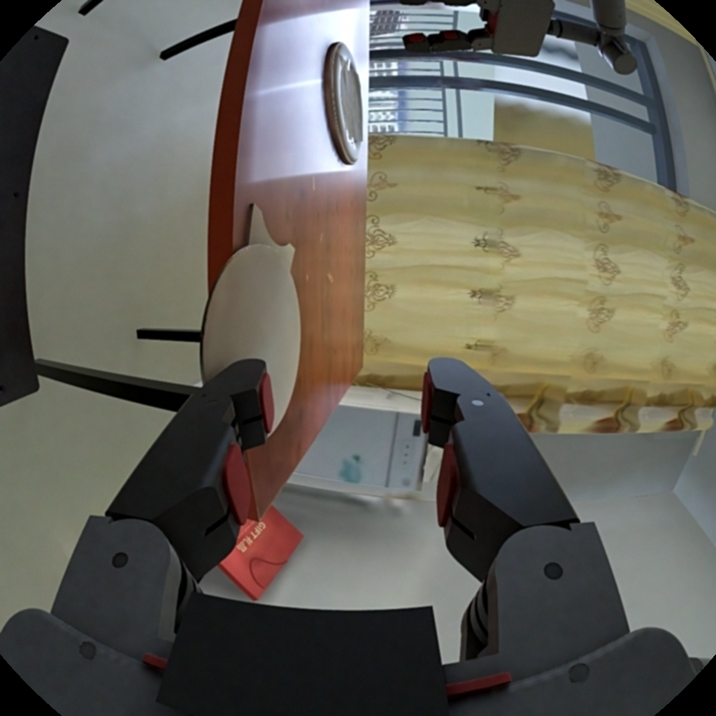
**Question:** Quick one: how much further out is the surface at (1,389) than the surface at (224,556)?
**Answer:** 11.5 cm more distance.

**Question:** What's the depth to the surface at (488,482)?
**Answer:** Its depth is about 9.7 cm.

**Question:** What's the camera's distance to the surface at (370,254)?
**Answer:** Maybe 113.9 cm.

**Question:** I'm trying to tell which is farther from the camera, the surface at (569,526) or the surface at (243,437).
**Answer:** I'd go with the surface at (243,437).

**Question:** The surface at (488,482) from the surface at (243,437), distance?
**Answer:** 13.4 cm or so.

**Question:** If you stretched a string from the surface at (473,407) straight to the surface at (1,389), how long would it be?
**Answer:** I get 51.3 cm.

